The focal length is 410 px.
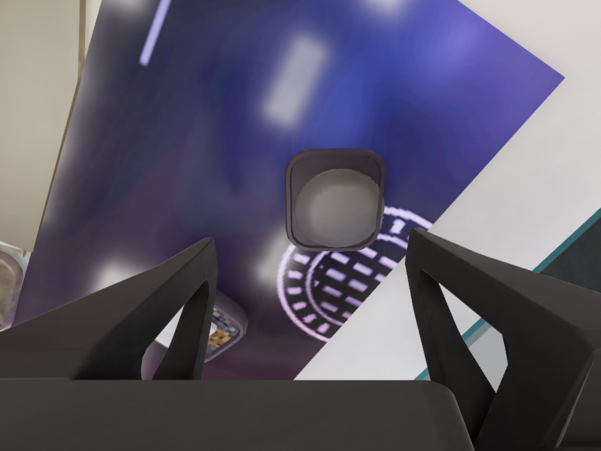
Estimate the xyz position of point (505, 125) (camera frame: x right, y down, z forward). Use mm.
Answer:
(69, -34, 139)

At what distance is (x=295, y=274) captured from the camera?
17.4 centimetres

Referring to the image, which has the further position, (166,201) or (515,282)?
(166,201)

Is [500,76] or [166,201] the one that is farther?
[166,201]

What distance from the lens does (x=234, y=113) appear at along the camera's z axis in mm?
137

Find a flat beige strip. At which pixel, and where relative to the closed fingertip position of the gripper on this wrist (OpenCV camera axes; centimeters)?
(0, 166), offset (-11.2, -2.9, 1.2)

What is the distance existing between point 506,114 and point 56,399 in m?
0.144

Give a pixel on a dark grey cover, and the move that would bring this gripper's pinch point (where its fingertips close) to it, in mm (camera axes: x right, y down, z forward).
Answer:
(327, 214), offset (6, -12, 18)

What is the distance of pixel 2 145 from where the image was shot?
142 mm

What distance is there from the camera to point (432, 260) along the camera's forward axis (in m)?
0.111

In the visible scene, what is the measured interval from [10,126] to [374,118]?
12.4cm

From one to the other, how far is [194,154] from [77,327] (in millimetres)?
90

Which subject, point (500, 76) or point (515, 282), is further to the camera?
point (500, 76)

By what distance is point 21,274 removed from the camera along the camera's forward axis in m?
0.173

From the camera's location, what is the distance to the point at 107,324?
6.6 cm

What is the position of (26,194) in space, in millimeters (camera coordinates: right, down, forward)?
(-103, -12, 152)

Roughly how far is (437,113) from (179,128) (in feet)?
0.286

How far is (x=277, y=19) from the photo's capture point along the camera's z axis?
12.2cm

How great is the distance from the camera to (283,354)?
201mm
